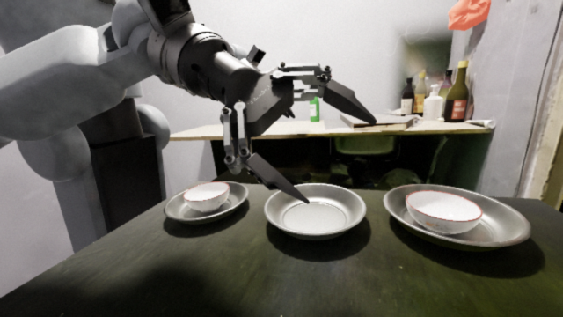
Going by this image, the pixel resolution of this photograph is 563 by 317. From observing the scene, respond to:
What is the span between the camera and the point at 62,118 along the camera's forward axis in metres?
0.27

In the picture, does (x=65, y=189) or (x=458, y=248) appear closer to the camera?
(x=458, y=248)

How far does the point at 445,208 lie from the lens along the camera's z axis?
0.33m

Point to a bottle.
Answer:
[314, 106]

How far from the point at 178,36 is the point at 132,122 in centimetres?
40.5

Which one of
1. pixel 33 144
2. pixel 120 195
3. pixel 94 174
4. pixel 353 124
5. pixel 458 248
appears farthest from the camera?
pixel 353 124

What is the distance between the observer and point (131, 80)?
0.27 meters

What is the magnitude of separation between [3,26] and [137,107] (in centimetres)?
24.9

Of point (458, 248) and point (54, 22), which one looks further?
point (54, 22)

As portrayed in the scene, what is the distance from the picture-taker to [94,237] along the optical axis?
0.50m

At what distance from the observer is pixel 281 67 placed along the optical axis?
0.699 feet

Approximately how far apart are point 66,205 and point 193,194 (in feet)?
1.08

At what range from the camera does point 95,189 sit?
471 mm

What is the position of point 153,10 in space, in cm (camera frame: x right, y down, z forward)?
(-11.8, -13.7, 19.5)

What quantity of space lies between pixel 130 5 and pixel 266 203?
0.32 m

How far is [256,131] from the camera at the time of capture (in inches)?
8.05

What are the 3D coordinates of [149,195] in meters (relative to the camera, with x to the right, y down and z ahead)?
(-0.375, 0.107, 0.604)

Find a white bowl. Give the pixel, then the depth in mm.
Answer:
(463, 211), 311 mm

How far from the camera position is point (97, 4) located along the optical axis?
1.381 feet
